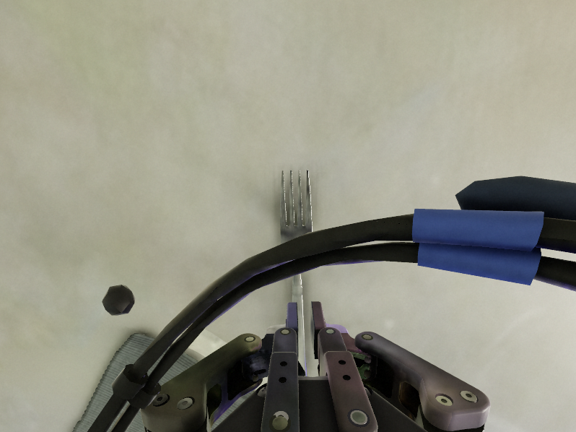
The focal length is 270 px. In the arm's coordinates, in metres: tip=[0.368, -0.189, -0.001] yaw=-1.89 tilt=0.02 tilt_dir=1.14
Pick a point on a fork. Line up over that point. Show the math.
Fork: pixel (288, 235)
Where the gripper would land: (302, 297)
Error right in the image: about -0.011 m
Error up in the image: about 0.050 m
Image right, in the arm's axes = (cos(yaw), sin(yaw)) = (cos(-1.89), sin(-1.89)) = (-0.314, -0.949)
Image up, in the arm's axes = (-sin(yaw), cos(yaw)) = (0.949, -0.314)
Move = error right * image right + error up * image up = -0.011 * (-0.314, -0.949) + 0.050 * (0.949, -0.314) = (0.051, -0.005) m
New position = tip + move = (0.368, -0.189) + (0.051, -0.005) = (0.419, -0.194) m
Length of the move = sqrt(0.051^2 + (-0.005)^2) = 0.051 m
Lined up before the move (within 0.02 m)? 0.051 >= 0.02, so no
